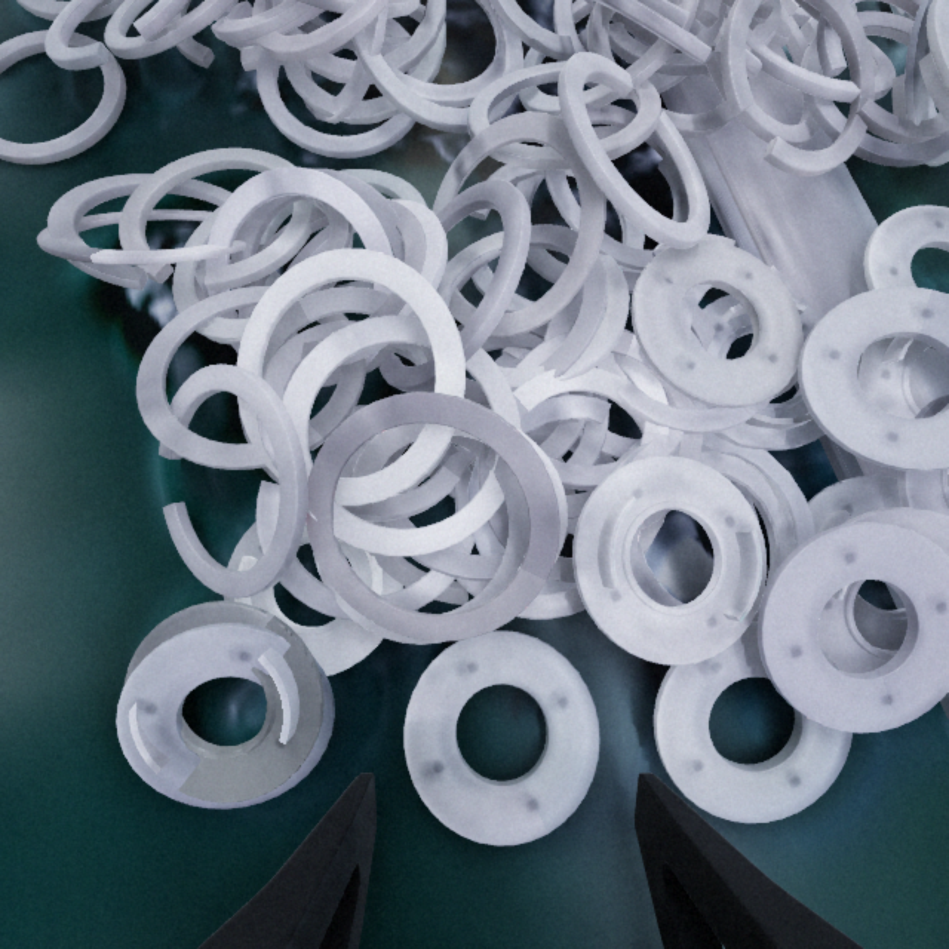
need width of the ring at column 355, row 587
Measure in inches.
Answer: The ring at column 355, row 587: about 2.0 in.
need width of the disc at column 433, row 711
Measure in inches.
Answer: The disc at column 433, row 711: about 1.8 in.
